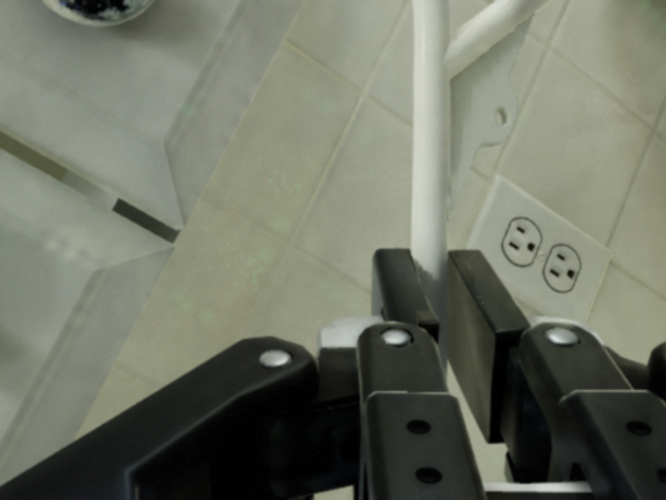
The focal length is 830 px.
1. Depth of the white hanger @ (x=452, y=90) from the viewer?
~16.7 cm
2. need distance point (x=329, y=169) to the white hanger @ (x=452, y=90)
~35.8 cm
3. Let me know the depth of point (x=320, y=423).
~11.8 cm
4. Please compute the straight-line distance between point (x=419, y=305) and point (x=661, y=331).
~54.8 cm
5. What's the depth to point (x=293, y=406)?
~11.7 cm
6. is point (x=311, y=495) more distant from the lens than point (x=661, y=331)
No
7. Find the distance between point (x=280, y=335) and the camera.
~50.5 cm
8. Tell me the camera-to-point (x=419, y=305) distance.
~14.1 cm
